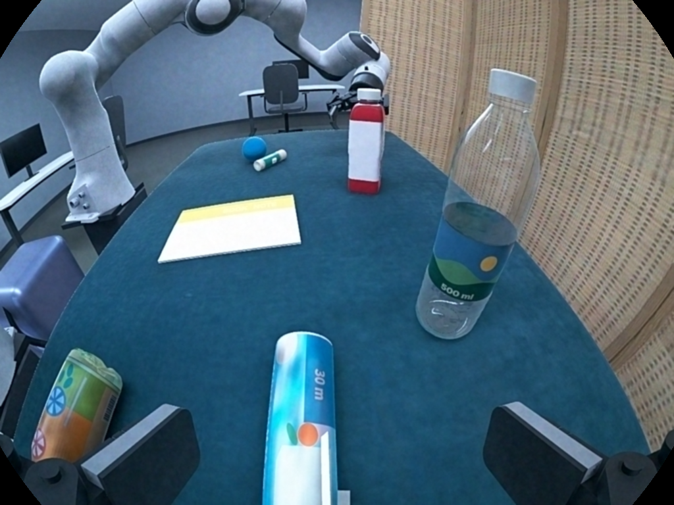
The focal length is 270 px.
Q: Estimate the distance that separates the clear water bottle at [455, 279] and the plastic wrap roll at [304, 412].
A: 14.4 cm
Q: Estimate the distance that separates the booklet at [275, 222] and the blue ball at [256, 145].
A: 31.3 cm
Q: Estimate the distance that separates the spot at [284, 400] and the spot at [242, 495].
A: 9.0 cm
